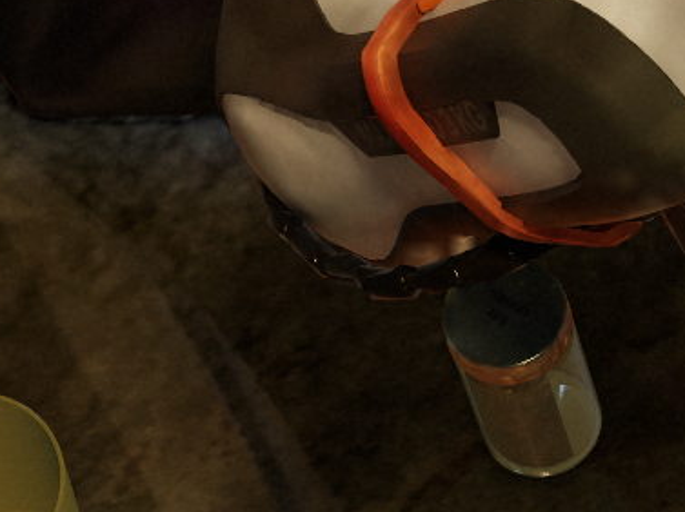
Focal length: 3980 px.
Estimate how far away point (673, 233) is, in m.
1.27
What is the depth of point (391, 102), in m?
0.94
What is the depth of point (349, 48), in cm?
98.6
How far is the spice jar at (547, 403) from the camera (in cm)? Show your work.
Physical size: about 4.3 cm
Endpoints: (479, 427), (594, 387)
Size in pixels = sqrt((594 - 479)^2 + (427 - 387)^2) = 122 px
Distance = focal length * physical size / size in pixels = 3980 * 4.3 / 122 = 140.3 cm
